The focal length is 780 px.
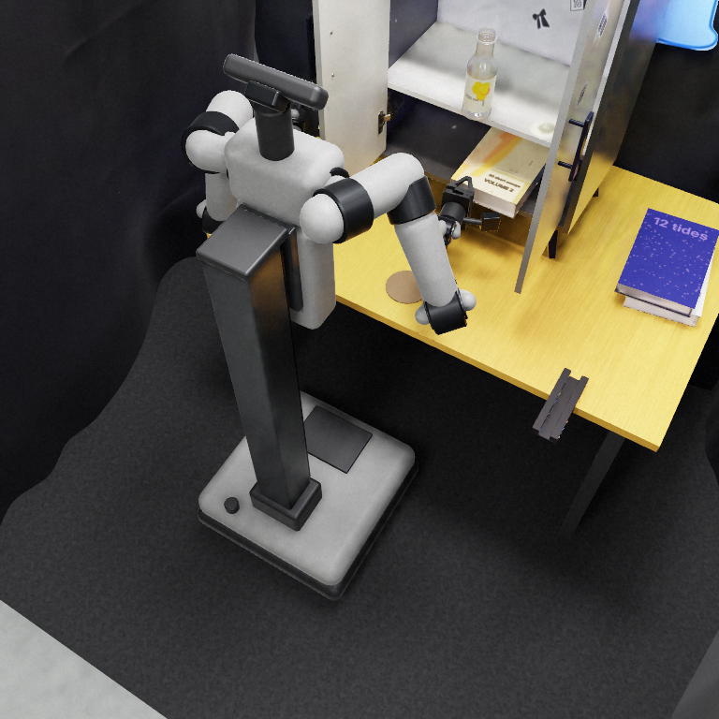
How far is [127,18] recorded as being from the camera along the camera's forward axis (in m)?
2.050

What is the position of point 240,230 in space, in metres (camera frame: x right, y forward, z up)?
(-0.207, 1.347, 0.223)

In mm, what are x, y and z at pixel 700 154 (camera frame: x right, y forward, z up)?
(904, 2057, 542)

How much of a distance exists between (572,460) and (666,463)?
0.960 feet

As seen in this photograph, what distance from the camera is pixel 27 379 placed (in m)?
2.198

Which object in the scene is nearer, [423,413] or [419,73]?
[419,73]

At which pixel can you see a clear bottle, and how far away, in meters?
(482,80), 1.664 meters

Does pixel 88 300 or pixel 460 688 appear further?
pixel 88 300

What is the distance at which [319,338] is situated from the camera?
2.739 m

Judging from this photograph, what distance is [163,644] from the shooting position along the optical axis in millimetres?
2135

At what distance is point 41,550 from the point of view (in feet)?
7.526

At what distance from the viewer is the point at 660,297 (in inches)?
70.41

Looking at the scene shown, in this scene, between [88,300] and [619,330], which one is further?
[88,300]

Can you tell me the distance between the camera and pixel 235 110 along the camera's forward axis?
142.9 cm

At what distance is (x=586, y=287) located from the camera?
1.902 metres

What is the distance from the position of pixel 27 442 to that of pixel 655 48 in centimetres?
201.2

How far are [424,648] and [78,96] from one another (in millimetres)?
1721

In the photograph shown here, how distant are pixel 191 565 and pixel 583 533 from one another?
1162 mm

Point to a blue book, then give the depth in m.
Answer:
(654,276), 1.825 m
